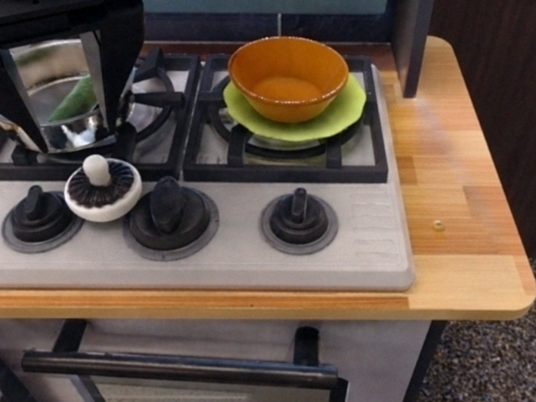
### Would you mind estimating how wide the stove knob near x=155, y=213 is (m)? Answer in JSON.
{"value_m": 0.046}

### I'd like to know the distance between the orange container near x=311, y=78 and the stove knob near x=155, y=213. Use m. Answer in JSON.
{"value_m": 0.154}

